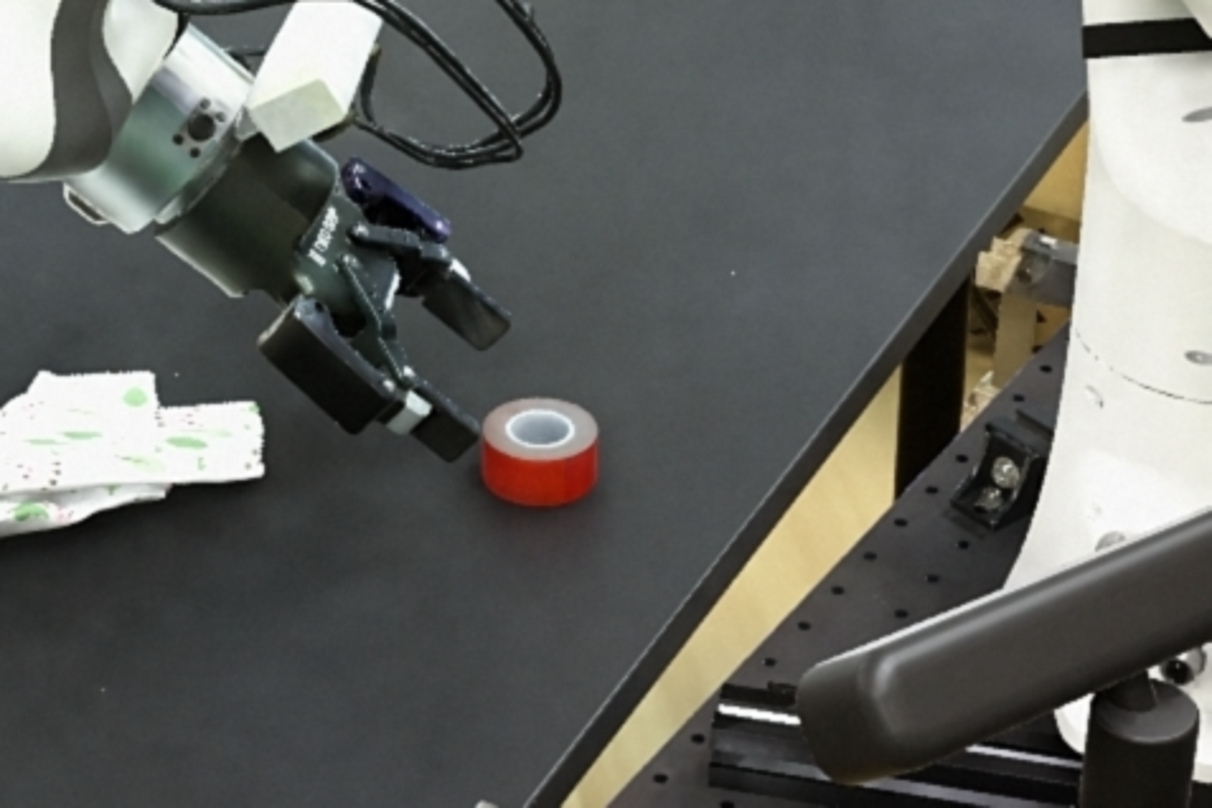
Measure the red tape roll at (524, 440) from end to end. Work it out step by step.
Actual span ≈ 5.0 cm
Endpoints: (483, 452), (596, 452)
Span in the image = 596 − 483 = 113 px
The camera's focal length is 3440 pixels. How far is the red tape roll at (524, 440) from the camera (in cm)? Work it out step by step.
Depth = focal length × actual span ÷ span in the image = 3440 × 5.0 ÷ 113 = 152.2 cm
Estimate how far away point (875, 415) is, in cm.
293.7
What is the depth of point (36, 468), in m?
1.489
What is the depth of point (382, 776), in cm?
136.3
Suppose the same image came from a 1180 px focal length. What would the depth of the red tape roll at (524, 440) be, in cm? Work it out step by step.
Depth = focal length × actual span ÷ span in the image = 1180 × 5.0 ÷ 113 = 52.2 cm
